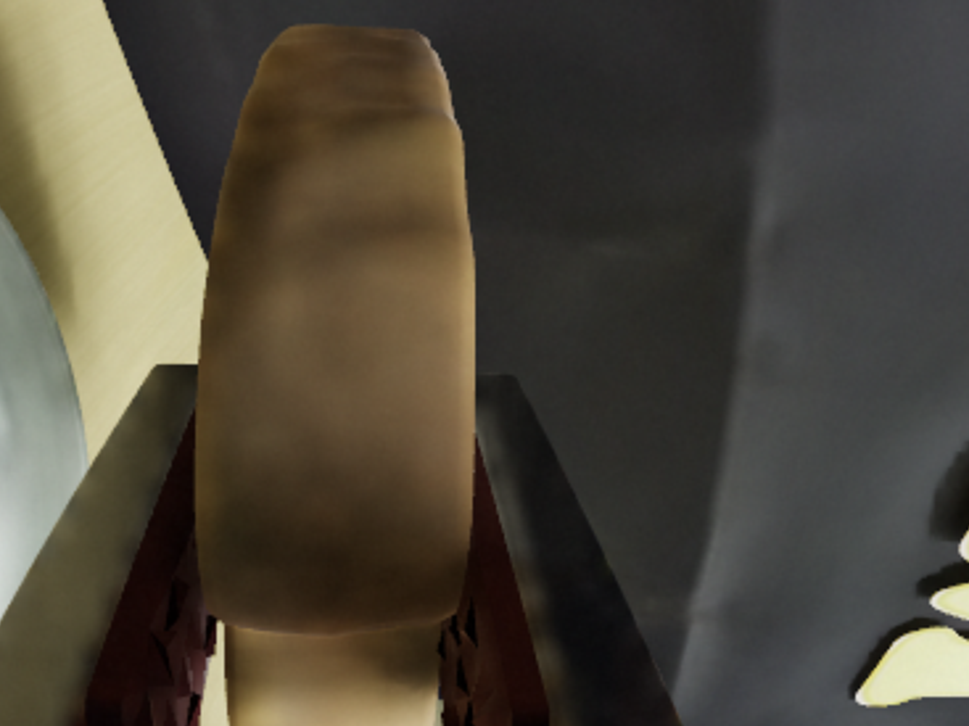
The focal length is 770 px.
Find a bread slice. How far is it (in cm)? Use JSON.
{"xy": [331, 339], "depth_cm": 4.5}
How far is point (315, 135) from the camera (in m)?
0.052
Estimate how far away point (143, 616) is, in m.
0.041
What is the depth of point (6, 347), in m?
0.173
